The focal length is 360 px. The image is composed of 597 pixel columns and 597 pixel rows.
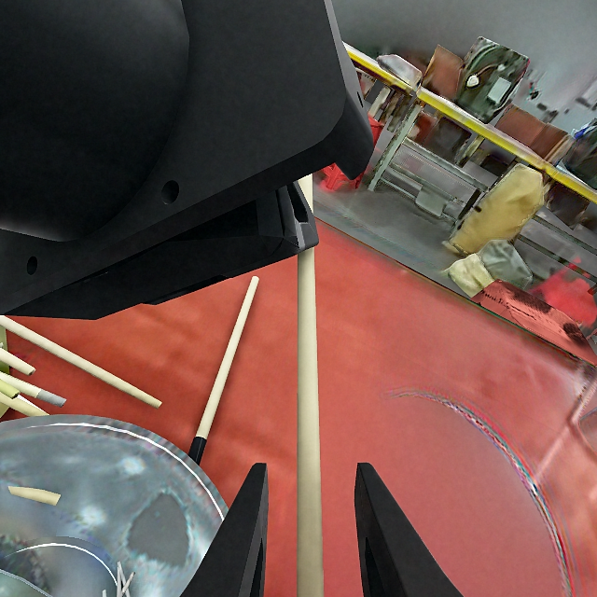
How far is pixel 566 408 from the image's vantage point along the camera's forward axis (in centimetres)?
46.8

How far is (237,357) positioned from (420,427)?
0.592 ft

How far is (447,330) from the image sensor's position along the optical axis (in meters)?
0.48

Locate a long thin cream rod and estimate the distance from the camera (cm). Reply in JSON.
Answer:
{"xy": [308, 530], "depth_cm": 10.0}

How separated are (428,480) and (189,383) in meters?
0.21

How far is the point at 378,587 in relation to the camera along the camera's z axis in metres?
0.07

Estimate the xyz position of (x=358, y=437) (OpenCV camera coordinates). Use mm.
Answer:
(49, 114, 296)

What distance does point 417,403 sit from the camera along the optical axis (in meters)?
0.35

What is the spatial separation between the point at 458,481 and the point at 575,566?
0.11m

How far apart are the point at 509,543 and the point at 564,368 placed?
36.5 cm

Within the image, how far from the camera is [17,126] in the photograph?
0.148 feet

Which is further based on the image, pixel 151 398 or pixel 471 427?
pixel 471 427

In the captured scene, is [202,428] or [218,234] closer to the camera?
[218,234]

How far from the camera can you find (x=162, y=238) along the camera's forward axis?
65mm

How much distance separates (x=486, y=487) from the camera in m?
0.32

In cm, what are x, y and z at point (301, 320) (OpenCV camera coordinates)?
(0.1, 0.8, 13.5)

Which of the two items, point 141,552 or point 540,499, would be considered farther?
point 540,499

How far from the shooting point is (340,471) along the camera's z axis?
26.7 cm
